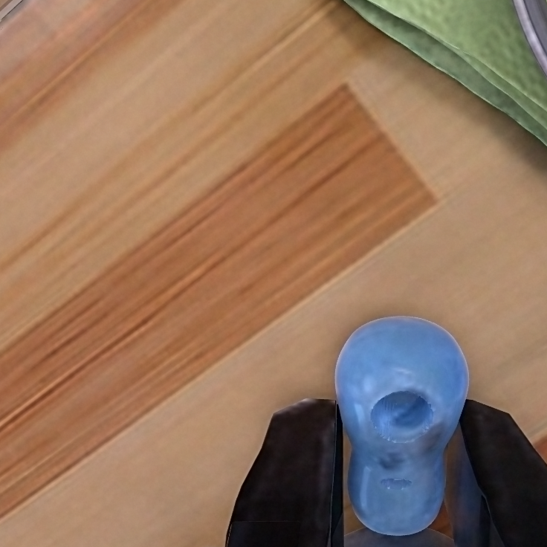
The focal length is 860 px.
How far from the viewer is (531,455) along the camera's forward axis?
0.465 ft

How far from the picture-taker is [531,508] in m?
0.129

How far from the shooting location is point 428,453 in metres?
0.149

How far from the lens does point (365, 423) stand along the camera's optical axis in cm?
14.7

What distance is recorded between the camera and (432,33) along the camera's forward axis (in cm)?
15.0

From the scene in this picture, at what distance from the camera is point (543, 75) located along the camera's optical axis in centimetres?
15.1

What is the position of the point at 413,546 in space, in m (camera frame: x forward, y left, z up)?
(0.169, -0.028, -0.054)

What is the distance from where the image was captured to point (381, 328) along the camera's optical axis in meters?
0.147

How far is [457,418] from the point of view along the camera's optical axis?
0.148m

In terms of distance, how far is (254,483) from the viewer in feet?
0.459
